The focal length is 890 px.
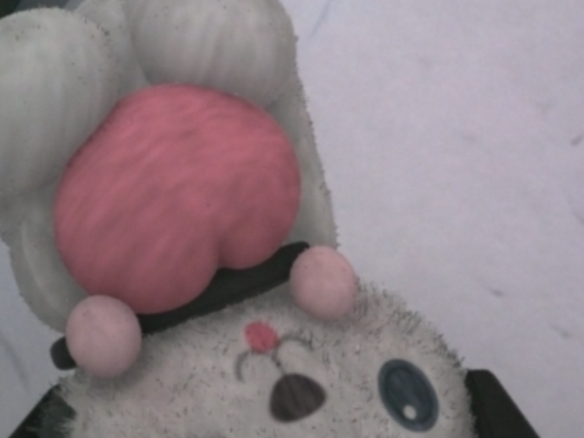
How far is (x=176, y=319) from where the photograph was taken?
107 mm

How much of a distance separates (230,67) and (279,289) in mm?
30

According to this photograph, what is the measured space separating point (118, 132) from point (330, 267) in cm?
3.0

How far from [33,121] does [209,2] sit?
0.03 meters

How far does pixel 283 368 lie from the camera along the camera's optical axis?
0.344ft

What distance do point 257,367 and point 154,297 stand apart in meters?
0.01

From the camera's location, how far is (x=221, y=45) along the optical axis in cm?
10.4

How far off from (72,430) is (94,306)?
0.60 inches

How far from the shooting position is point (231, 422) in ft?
0.32

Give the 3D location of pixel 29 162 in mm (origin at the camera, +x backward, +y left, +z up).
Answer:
(-99, 29, 6)

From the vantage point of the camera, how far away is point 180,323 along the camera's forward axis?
11.0 centimetres

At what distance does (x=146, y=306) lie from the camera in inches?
4.07

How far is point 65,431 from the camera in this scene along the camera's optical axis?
104 mm

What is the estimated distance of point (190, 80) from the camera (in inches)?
4.21

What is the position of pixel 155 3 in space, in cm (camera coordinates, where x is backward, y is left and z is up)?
(-10.7, 1.6, 2.6)

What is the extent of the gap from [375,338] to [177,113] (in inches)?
1.48

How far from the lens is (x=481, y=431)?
109mm

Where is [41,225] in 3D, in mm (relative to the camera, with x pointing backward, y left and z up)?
(-106, 30, -1)
